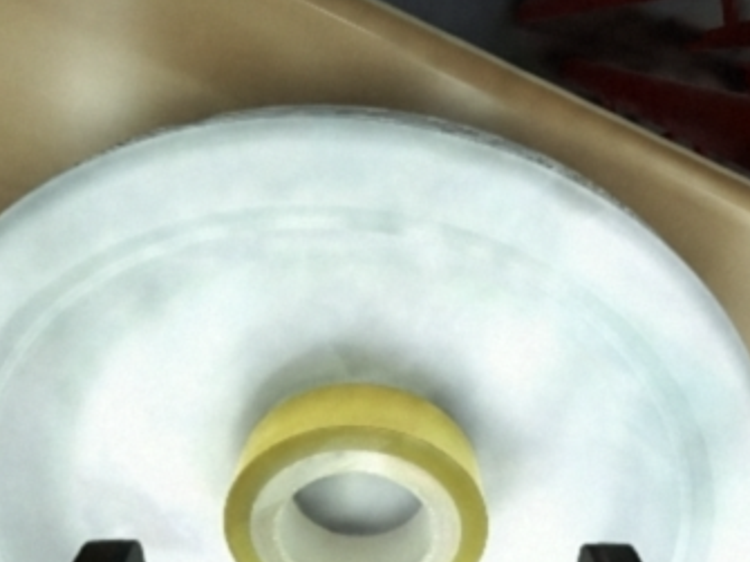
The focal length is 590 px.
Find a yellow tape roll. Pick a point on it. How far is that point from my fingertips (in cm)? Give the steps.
Where the fingertips would meet: at (358, 555), depth: about 9.2 cm
Yellow tape roll: at (345, 426), depth: about 9.2 cm
Forward = object depth - fingertip depth = 9.2 - 9.2 = 0.0 cm
Right of the fingertips: about -0.2 cm
Down from the fingertips: about -2.0 cm
Straight-line distance = sqrt(forward^2 + right^2 + down^2) = sqrt(0.0^2 + (-0.2)^2 + (-2.0)^2) = 2.0 cm
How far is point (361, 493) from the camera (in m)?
0.115
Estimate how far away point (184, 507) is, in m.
0.118
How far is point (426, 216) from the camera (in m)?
0.076
